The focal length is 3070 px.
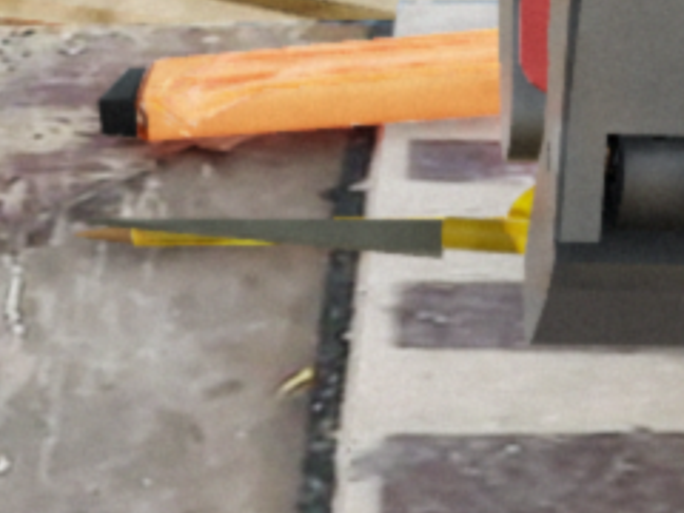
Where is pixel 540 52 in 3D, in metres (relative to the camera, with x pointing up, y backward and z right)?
(0.046, -0.687, 0.044)

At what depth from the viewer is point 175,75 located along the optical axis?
855 mm

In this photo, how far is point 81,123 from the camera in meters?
0.87

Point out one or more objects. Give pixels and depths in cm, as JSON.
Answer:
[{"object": "orange utility knife", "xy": [408, 69], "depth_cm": 85.0}, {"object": "yellow scissors", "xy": [408, 235], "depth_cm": 68.9}]

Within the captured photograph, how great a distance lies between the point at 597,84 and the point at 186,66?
0.30 meters

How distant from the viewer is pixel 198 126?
0.85 m

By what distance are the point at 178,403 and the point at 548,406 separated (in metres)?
0.09

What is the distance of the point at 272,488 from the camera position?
2.385ft

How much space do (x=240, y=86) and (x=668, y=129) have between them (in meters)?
0.28

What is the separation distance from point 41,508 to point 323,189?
150mm

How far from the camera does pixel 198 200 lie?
0.83 meters

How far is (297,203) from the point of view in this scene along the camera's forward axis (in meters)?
0.83

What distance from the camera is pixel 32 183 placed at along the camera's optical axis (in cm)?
84.4

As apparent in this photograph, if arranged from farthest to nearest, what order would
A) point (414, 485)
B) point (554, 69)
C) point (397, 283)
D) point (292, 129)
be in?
1. point (292, 129)
2. point (397, 283)
3. point (414, 485)
4. point (554, 69)

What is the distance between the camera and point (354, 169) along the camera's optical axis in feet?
2.76

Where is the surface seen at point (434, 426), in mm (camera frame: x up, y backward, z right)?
(-41, -738, 22)

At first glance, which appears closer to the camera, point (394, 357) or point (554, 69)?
point (554, 69)
